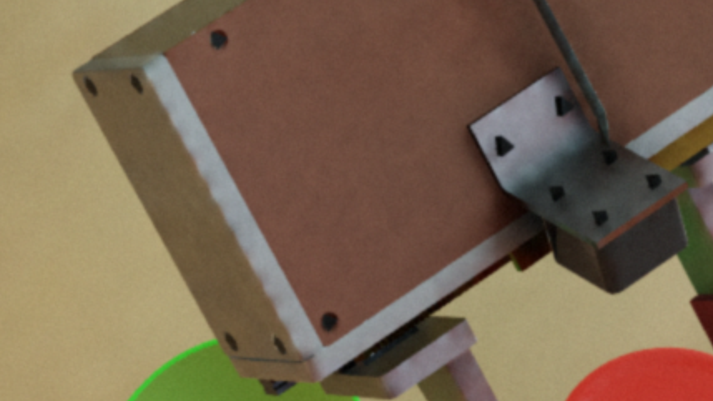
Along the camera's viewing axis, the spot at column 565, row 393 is 134.7 centimeters out.
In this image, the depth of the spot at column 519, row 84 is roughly 110.9 centimeters.
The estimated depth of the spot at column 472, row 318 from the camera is 136.8 centimeters.
